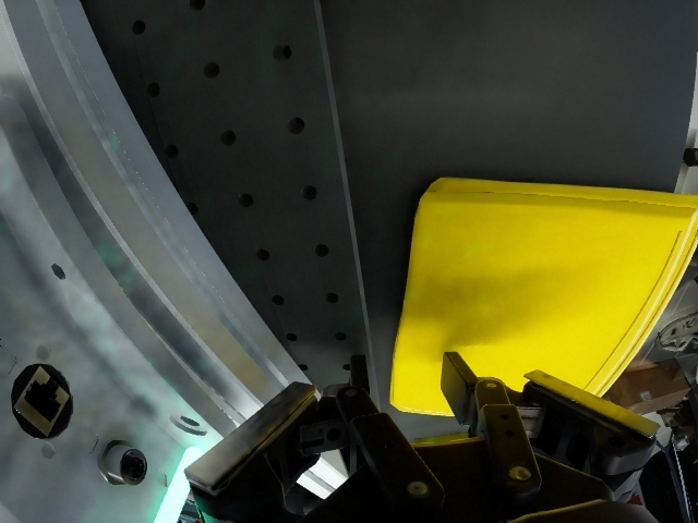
Say whether pixel x=332, y=482 is located less than 10 centimetres from the camera that shot this.

No.

Distance of pixel x=85, y=32 from the lens?

8.1 centimetres.

Which is farther out, pixel x=634, y=230 or pixel x=616, y=471?

Pixel x=634, y=230.

Say the depth of pixel x=618, y=446.

7.1 centimetres.

Is pixel x=362, y=326 in excess of 32 centimetres from the lens?

No.

